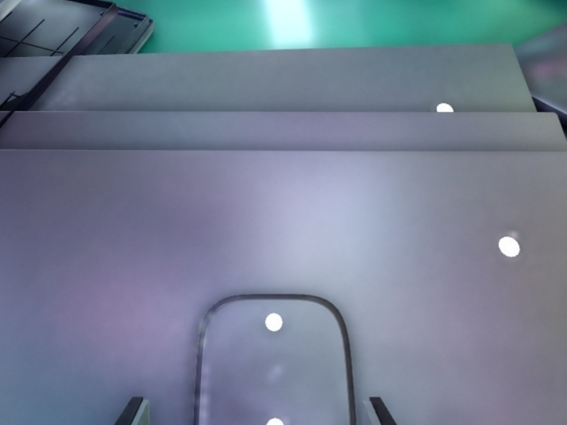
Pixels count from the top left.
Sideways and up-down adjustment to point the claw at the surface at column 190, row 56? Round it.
Left by 0.05 m and up by 0.17 m
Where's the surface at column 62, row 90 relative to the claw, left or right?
Left
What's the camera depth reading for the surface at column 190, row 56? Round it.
0.33 m
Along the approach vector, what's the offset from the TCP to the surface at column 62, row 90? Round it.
0.14 m
